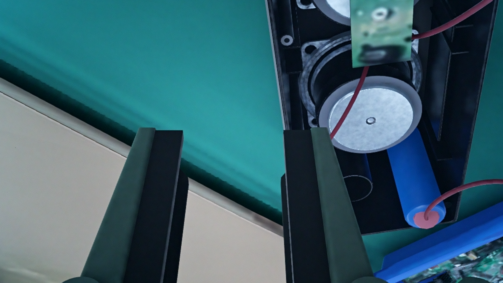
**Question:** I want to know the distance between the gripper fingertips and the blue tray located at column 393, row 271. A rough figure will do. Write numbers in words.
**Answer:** Thirty centimetres.

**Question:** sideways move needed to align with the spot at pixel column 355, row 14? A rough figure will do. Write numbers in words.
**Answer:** Right by five centimetres.

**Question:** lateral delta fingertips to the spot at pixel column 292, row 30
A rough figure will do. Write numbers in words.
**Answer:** Right by two centimetres.

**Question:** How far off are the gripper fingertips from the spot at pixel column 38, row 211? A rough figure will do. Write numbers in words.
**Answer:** Twenty-seven centimetres.

